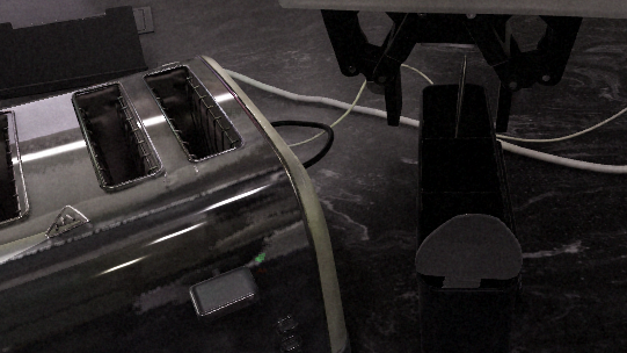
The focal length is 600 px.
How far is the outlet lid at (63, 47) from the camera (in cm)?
81.8
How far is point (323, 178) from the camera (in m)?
0.633
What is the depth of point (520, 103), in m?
0.744
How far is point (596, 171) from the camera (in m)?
0.620
